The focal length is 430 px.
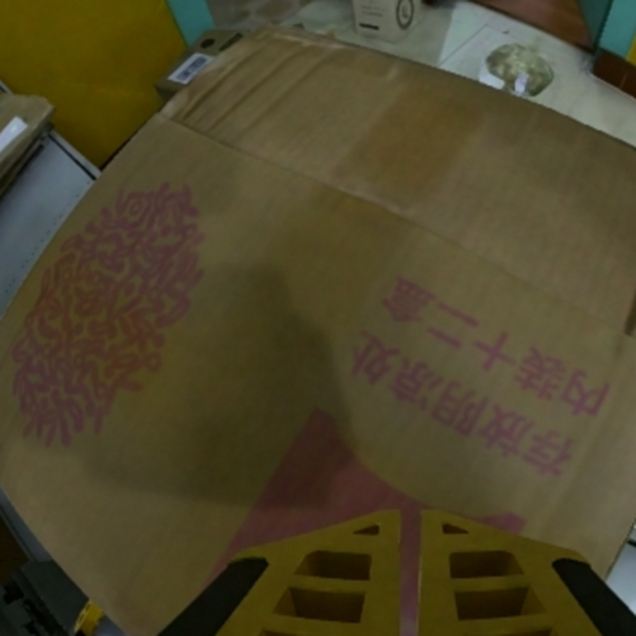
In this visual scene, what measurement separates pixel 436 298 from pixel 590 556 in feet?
0.36

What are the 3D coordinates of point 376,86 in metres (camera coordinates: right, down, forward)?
(0.027, -0.118, 0.193)

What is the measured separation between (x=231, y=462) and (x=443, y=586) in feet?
0.37

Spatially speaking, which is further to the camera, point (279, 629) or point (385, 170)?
point (385, 170)

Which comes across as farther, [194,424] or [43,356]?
[43,356]

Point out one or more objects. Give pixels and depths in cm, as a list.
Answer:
- small white cardboard box (402,4): 140.2 cm

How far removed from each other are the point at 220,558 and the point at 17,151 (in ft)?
2.05

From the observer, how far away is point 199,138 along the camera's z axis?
19.7 centimetres

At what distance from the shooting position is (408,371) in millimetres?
143

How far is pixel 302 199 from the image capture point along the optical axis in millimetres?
171

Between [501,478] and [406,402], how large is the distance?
42mm

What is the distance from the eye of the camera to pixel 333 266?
159mm

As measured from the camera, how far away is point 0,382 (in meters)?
0.18

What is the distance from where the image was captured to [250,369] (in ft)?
0.52

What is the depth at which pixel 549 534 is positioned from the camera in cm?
11.6

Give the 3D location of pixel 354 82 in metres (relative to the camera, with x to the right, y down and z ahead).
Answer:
(0.016, -0.122, 0.197)

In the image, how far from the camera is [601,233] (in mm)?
143

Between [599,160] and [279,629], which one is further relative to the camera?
[599,160]
